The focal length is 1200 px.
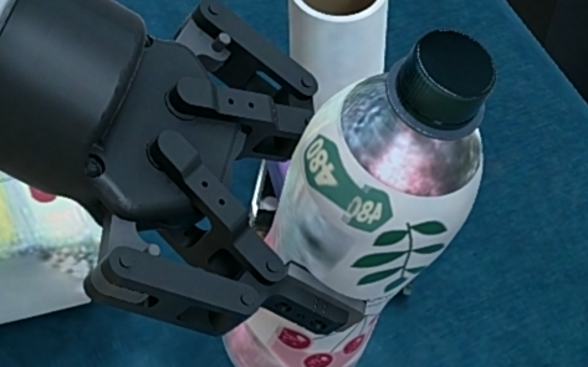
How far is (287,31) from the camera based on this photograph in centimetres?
80.0

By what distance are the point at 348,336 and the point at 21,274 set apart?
206mm

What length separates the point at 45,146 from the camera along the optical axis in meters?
0.41

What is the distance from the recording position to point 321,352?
0.50 metres

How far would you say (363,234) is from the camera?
419 mm

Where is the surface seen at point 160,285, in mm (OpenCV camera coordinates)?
(-46, 35, 415)

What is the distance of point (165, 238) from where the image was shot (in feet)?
1.50

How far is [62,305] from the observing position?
649 mm

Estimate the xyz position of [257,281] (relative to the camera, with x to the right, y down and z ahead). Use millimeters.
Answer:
(-13, 36, 443)

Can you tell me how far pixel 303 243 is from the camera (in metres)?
0.44

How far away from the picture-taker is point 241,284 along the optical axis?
17.04 inches

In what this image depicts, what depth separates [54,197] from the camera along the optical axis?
24.50 inches

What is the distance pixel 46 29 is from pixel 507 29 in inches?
18.29

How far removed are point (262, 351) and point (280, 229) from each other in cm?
7.0

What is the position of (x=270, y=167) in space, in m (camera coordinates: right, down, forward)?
(-0.013, -0.009, 0.652)
